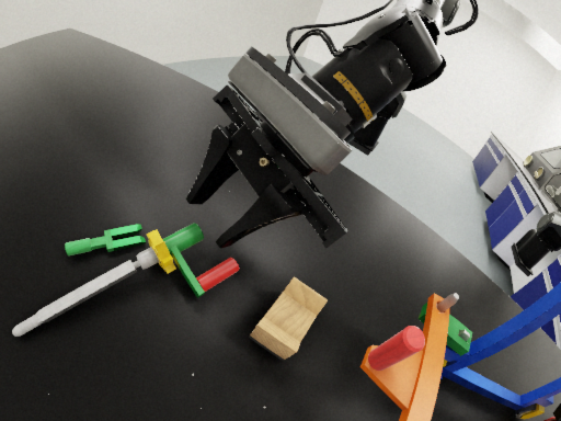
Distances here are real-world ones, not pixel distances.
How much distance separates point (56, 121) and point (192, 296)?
1.364 feet

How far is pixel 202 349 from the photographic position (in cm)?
17.9

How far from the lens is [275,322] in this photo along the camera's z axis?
188mm

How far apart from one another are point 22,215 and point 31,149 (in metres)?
0.148

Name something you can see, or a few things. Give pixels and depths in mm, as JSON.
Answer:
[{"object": "green two-pronged fork", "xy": [88, 243], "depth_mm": 192}, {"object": "crank shaft", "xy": [168, 251], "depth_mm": 197}, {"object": "cradle", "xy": [295, 315], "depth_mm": 198}]

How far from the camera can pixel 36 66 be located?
0.459 m

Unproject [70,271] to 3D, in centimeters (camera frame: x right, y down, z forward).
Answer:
(-19.9, 5.8, 17.8)

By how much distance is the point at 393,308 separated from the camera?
0.259 meters

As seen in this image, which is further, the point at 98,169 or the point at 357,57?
the point at 98,169

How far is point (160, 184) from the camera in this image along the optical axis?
0.288 m

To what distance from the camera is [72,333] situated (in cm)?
14.4

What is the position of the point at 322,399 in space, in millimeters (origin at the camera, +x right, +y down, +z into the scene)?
(36, 161, 173)

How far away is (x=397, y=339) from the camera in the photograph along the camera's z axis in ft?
0.378

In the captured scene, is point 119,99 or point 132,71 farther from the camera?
point 132,71

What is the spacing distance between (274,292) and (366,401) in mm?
141

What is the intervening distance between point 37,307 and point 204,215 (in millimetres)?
206

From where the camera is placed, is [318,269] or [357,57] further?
[318,269]

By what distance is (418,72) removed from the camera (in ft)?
0.526
